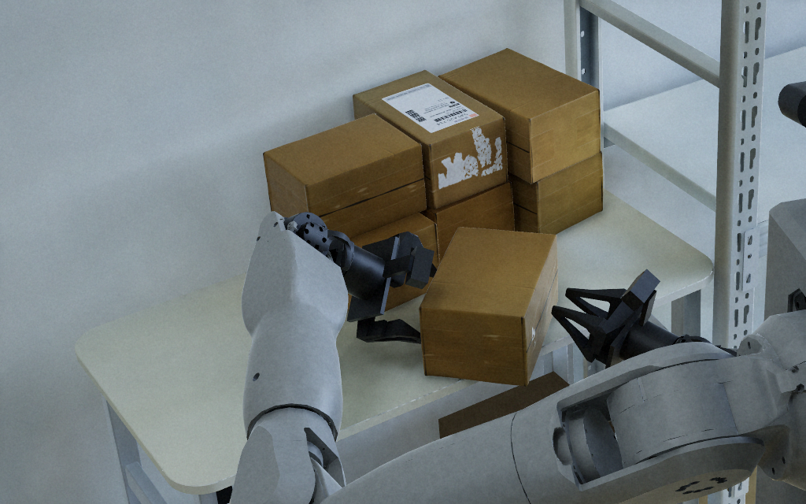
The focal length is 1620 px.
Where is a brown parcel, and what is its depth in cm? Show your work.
Pixel: (386, 171)
Edge pixels: (270, 208), (421, 155)
Size in pixels = √((421 − 270)² + (208 − 155)²) = 160 px
Physical size ≈ 21.5 cm
Depth = focal length × physical size / size in pixels = 1620 × 21.5 / 160 = 217.7 cm
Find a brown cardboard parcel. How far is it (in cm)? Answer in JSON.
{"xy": [475, 282], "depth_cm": 198.4}
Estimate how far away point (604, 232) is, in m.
2.258
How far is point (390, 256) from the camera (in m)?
1.981
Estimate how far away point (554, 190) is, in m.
2.223
